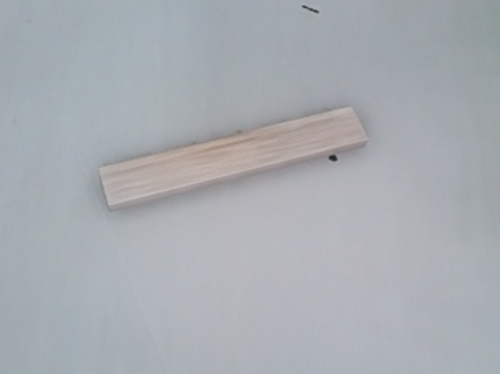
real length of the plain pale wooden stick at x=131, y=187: 10.8 cm
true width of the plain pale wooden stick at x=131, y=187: 1.8 cm
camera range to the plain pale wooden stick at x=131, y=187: 24.7 cm
